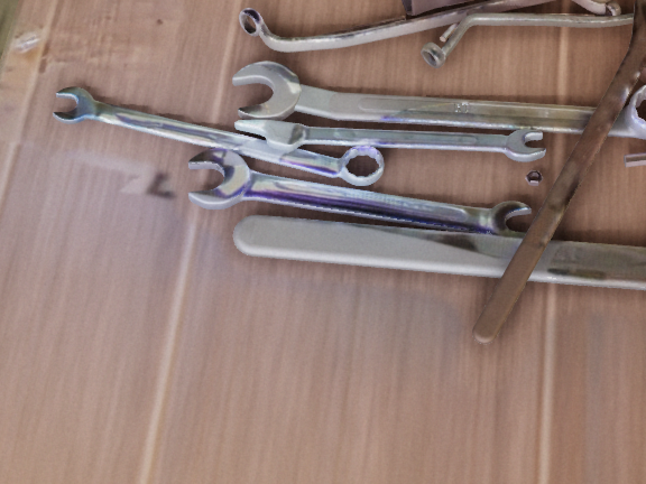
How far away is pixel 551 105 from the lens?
62.4 cm

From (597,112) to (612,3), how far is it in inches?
2.40

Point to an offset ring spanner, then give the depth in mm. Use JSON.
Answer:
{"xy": [259, 29], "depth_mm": 647}

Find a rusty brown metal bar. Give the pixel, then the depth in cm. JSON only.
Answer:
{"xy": [550, 213], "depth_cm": 58.8}

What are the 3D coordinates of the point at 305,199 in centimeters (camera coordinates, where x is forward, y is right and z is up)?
(60.4, -0.7, 1.8)

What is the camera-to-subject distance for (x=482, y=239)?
1.928 feet

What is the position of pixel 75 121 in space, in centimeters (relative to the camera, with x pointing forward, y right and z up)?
(63.1, -10.8, 5.3)

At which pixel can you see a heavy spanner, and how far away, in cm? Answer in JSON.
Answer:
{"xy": [409, 249], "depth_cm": 58.6}

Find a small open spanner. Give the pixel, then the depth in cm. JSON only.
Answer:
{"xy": [301, 135], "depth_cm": 61.5}

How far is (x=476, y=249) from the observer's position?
23.05 inches

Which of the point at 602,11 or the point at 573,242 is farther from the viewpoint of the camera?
the point at 602,11

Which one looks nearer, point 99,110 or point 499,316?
point 499,316

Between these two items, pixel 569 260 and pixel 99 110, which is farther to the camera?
pixel 99 110

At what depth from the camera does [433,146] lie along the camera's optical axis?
61.4 cm

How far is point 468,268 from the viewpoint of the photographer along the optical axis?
0.582m

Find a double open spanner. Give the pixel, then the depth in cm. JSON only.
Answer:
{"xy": [390, 208], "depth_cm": 60.0}

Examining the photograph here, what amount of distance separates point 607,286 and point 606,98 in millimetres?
86

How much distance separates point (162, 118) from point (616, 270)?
0.668ft

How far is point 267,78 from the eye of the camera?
0.632 meters

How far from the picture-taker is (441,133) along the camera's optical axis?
617 millimetres

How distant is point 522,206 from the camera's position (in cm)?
59.8

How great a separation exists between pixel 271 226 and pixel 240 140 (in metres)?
0.048

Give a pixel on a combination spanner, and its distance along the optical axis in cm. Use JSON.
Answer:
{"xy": [322, 101], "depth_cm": 62.8}
